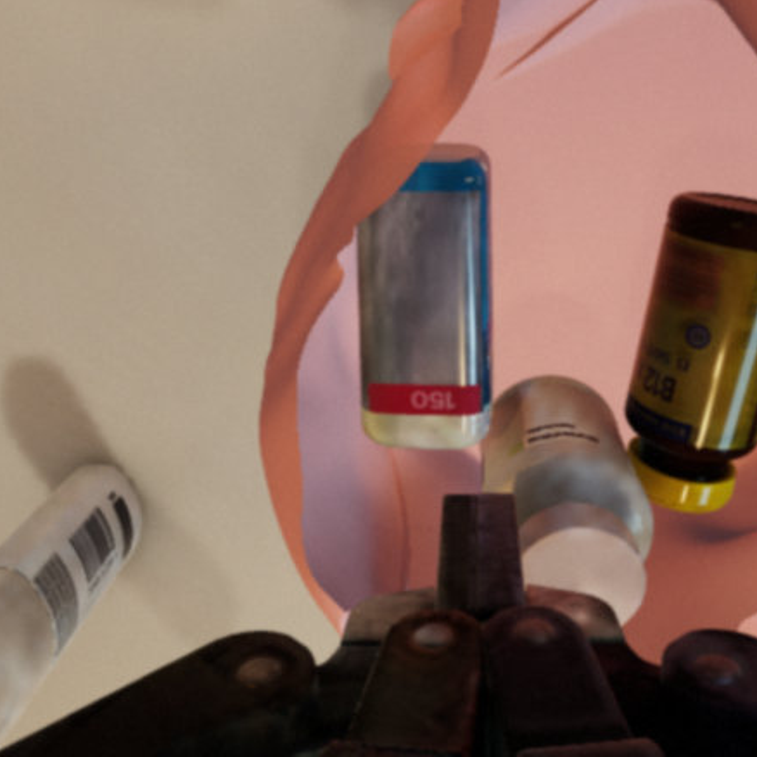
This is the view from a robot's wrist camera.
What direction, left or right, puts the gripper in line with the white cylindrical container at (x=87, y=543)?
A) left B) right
A
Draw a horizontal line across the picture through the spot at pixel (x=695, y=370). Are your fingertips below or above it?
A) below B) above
A
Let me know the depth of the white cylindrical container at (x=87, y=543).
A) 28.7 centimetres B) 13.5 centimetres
A
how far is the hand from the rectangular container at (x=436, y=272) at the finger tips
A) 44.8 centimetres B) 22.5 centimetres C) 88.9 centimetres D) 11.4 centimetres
D
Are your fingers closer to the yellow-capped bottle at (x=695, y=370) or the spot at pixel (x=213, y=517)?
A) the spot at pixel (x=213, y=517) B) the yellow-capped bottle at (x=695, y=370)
B
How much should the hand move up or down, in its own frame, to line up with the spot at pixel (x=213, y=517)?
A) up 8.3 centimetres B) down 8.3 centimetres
B
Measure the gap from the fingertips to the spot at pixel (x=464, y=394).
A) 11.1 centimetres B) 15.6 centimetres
A
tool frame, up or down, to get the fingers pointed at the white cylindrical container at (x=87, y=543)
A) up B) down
B
